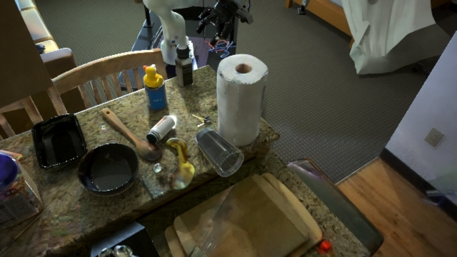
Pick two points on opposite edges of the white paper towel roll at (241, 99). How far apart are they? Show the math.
Real size ≈ 14.5 cm
Opposite edges: (217, 96), (262, 103)
Size in pixels = √((262 − 217)² + (103 − 96)²) = 46 px
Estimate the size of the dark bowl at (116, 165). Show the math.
Real size ≈ 18.4 cm
Opposite edges: (77, 170), (139, 170)
Size in pixels = 139 − 77 = 62 px
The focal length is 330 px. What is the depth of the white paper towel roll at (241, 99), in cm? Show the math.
Depth = focal length × real size / size in pixels = 330 × 14.5 / 46 = 104.0 cm
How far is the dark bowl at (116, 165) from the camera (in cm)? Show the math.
Depth = focal length × real size / size in pixels = 330 × 18.4 / 62 = 97.9 cm
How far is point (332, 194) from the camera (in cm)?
138.3
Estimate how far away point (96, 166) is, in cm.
103.7
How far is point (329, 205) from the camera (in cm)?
134.5
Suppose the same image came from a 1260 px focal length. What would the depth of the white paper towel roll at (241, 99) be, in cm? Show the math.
Depth = focal length × real size / size in pixels = 1260 × 14.5 / 46 = 397.2 cm
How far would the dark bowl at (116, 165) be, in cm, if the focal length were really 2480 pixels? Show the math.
Depth = focal length × real size / size in pixels = 2480 × 18.4 / 62 = 736.0 cm
